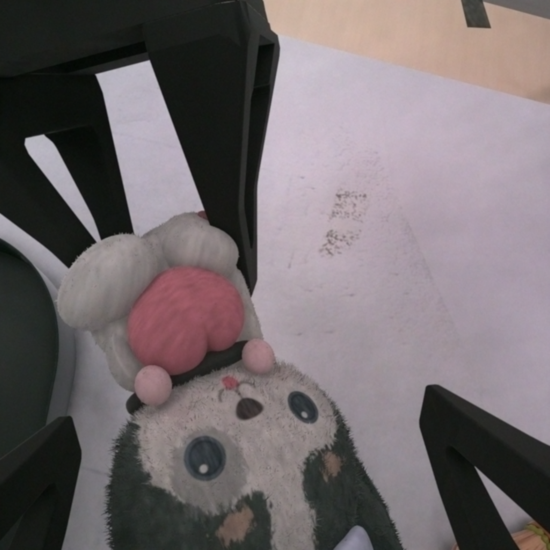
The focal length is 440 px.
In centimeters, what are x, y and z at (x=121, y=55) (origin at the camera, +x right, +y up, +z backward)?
(-4.5, 6.4, -12.8)

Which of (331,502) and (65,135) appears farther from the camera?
(65,135)

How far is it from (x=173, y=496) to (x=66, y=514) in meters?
0.030

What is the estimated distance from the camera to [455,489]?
0.098 meters

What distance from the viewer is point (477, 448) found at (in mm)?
88

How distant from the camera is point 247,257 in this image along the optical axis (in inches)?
5.05

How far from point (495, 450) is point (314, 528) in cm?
4.4

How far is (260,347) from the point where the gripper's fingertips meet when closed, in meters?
0.018

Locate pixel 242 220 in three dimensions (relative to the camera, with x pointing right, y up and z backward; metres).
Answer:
(-0.009, 0.015, -0.120)

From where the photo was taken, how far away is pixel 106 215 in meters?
0.144

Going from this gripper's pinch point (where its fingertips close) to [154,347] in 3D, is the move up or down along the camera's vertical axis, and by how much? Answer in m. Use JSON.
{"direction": "up", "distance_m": 0.020}

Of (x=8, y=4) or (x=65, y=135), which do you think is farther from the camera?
(x=65, y=135)

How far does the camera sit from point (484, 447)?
0.086m

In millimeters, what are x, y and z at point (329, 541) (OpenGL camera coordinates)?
(13, -61, -101)

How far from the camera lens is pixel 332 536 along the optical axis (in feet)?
0.339

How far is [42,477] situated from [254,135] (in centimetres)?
10.5

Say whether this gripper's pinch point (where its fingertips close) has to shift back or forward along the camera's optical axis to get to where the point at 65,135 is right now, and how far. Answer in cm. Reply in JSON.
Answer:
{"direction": "forward", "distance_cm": 3.1}

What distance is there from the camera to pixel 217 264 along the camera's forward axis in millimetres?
116

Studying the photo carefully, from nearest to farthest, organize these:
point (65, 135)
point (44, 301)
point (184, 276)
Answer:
point (184, 276) < point (65, 135) < point (44, 301)

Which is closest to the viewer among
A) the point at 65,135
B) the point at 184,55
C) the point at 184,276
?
the point at 184,55

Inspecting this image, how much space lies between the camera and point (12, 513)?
8.0cm

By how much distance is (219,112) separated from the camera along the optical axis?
0.308 ft

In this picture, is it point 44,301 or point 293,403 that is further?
point 44,301

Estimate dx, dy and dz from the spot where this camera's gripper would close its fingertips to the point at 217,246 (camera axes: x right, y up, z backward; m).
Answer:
(-0.010, 0.044, -0.002)

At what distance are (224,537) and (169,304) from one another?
0.051 metres

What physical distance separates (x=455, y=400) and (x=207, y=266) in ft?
0.223

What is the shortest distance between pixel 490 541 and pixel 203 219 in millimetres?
98
